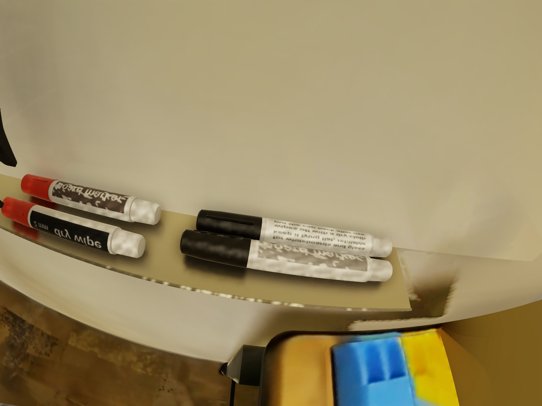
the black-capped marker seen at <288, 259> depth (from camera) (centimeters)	14.4
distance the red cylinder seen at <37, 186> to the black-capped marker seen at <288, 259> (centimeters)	20.0
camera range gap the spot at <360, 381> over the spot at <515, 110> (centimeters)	6.8
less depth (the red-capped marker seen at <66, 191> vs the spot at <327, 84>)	spot at <327, 84>
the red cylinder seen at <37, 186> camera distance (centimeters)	13.9
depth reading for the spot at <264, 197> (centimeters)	15.8
